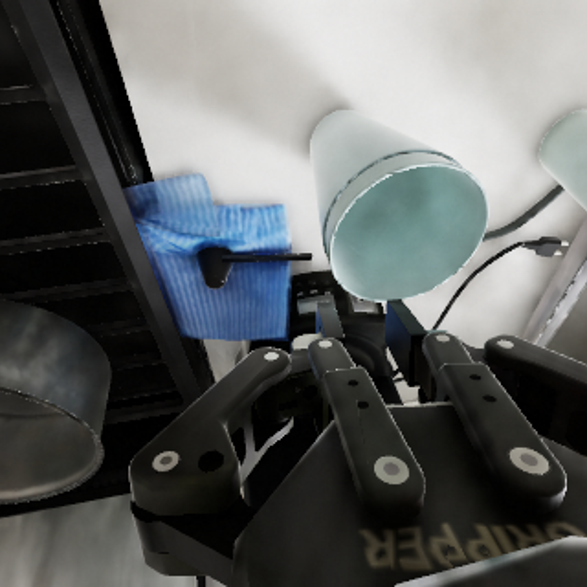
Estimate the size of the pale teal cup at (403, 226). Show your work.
Physical span ≈ 8.9 cm
Opposite edges: (343, 287), (461, 169)
Span in the image = √((461 - 343)² + (287 - 169)²) = 167 px
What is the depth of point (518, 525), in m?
0.06
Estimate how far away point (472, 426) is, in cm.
7.7
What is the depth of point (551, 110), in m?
0.32
